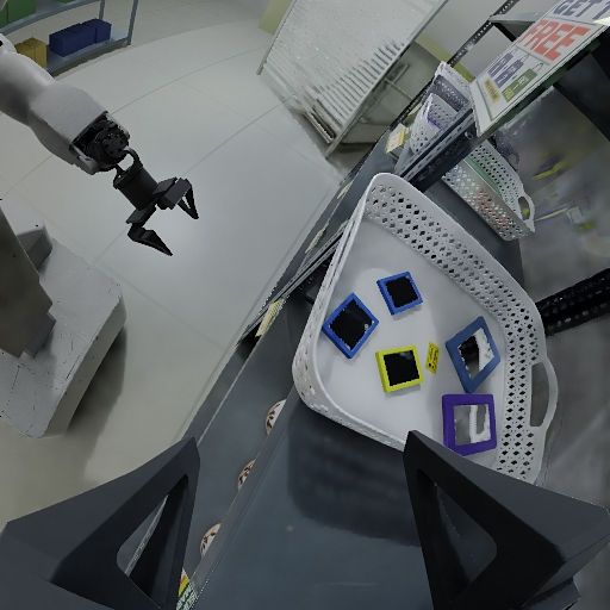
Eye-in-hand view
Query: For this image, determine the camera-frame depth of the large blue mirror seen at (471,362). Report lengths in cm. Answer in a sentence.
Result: Seen from the camera, the large blue mirror seen at (471,362) lies at a depth of 35.4 cm.
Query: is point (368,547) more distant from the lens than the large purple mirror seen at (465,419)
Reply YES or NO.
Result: NO
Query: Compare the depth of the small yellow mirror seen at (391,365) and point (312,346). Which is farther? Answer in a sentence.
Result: Depth comparison of the small yellow mirror seen at (391,365) and point (312,346): the farther is the small yellow mirror seen at (391,365).
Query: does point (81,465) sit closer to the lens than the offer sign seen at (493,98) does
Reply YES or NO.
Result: NO
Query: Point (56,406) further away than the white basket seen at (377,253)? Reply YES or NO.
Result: YES
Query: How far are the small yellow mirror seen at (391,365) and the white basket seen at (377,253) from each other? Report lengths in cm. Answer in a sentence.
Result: As the crow flies, the small yellow mirror seen at (391,365) to the white basket seen at (377,253) is 13.0 cm.
